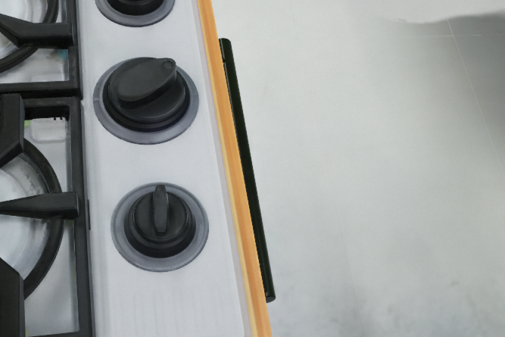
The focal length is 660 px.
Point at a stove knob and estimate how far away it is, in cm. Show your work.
Location: (129, 98)
Edges: (102, 95), (190, 95)
Apparent size = 190 - 102 = 88 px
True size ~ 4.9 cm
Distance from the camera = focal length * true size / apparent size = 660 * 4.9 / 88 = 36.8 cm
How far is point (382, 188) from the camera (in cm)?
106.0
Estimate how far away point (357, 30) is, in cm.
121.9
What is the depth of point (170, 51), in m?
0.40
